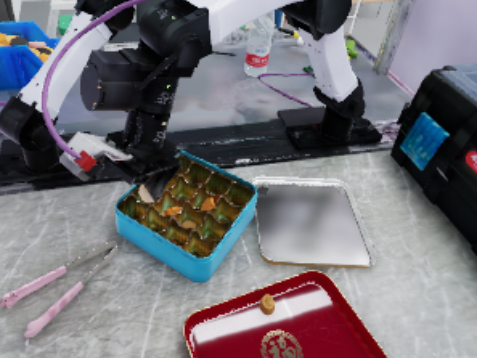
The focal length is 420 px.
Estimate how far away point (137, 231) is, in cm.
66.2
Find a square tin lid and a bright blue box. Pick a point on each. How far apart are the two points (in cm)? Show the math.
Square tin lid: at (297, 215), depth ≈ 74.2 cm
Bright blue box: at (161, 246), depth ≈ 64.0 cm
Offset in the image plane ≈ 24.1 cm
Depth offset = 74.2 − 64.0 = 10.2 cm
Distance = √(offset in the image plane² + depth offset²) = √(24.1² + 10.2²) = 26.2 cm
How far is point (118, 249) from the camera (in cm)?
68.1
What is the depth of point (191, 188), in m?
0.74
